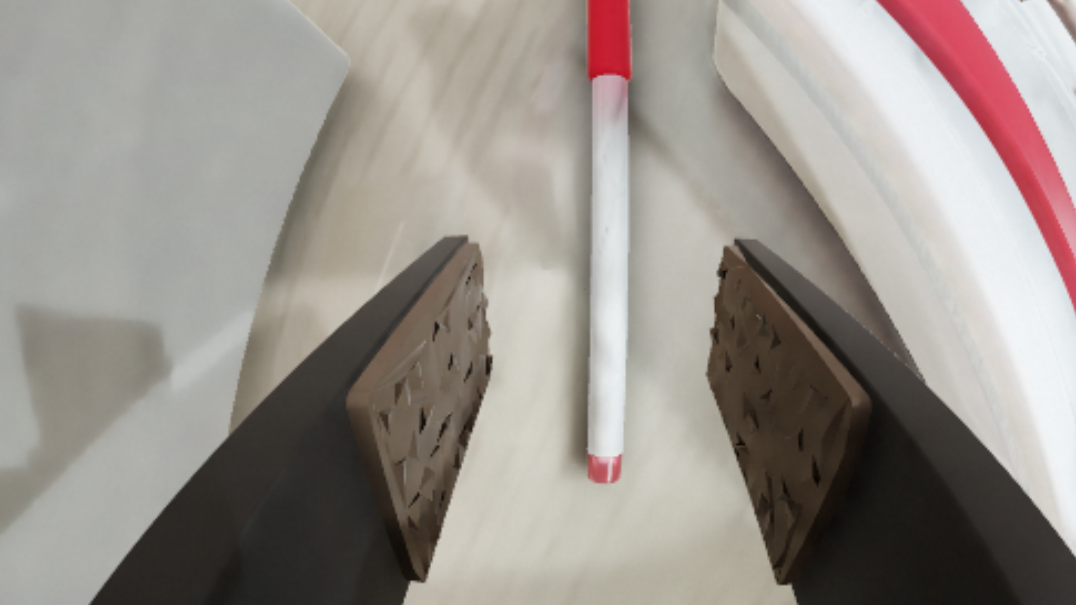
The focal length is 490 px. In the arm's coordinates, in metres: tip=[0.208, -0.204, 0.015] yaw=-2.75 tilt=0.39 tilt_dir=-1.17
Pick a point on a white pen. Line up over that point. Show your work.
White pen: pixel (613, 329)
Where the gripper would land: (597, 308)
Error right in the image ~ 0.004 m
Error up in the image ~ -0.005 m
Image right, in the arm's axes = (cos(yaw), sin(yaw)) = (cos(-2.75), sin(-2.75)) = (-0.924, -0.382)
Image up, in the arm's axes = (-sin(yaw), cos(yaw)) = (0.382, -0.924)
Move = error right * image right + error up * image up = 0.004 * (-0.924, -0.382) + (-0.005) * (0.382, -0.924) = (-0.006, 0.003) m
Goal = tip + move = (0.208, -0.204) + (-0.006, 0.003) = (0.202, -0.201) m
Distance to move = sqrt((-0.006)**2 + 0.003**2) = 0.007 m
Lined up before the move (within 0.02 m)? 0.007 < 0.02, so yes
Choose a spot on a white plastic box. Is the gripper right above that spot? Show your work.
White plastic box: pixel (868, 202)
Where the gripper would land: (597, 308)
Error right in the image ~ 0.060 m
Error up in the image ~ 0.025 m
Image right, in the arm's axes = (cos(yaw), sin(yaw)) = (cos(-2.75), sin(-2.75)) = (-0.924, -0.382)
Image up, in the arm's axes = (-sin(yaw), cos(yaw)) = (0.382, -0.924)
Move = error right * image right + error up * image up = 0.060 * (-0.924, -0.382) + 0.025 * (0.382, -0.924) = (-0.046, -0.046) m
Goal = tip + move = (0.208, -0.204) + (-0.046, -0.046) = (0.162, -0.250) m
Distance to move = sqrt((-0.046)**2 + (-0.046)**2) = 0.065 m
Lined up (within 0.02 m)? 0.065 >= 0.02, so no
